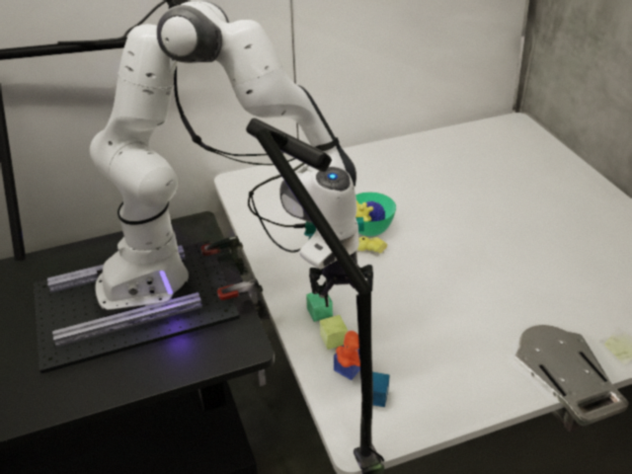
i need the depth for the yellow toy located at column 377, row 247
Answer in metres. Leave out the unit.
1.91
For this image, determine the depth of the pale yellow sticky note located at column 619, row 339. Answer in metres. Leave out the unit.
1.66
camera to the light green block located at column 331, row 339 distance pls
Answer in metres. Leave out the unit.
1.64
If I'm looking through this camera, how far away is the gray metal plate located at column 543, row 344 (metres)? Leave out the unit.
1.63
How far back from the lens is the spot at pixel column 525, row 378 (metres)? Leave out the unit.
1.57
